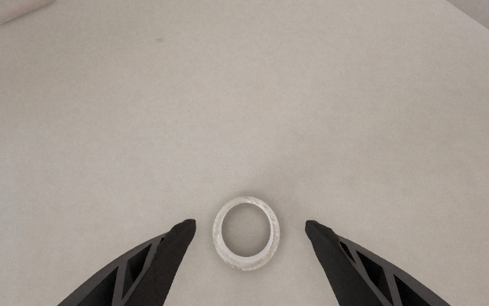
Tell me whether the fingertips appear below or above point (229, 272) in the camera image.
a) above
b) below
a) above
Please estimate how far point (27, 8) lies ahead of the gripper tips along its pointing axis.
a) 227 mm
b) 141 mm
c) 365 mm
b) 141 mm
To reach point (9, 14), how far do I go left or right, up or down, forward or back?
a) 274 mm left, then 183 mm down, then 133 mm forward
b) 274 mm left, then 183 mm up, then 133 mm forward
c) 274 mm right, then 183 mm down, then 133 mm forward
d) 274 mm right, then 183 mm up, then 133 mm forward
b) 274 mm left, then 183 mm up, then 133 mm forward
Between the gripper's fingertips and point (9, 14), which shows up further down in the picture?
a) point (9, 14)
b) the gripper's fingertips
b) the gripper's fingertips
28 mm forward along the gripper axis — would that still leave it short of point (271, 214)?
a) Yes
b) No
b) No
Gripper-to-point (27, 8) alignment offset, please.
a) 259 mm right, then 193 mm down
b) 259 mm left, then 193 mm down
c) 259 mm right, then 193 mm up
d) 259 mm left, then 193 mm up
d) 259 mm left, then 193 mm up
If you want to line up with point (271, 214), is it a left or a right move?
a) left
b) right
b) right
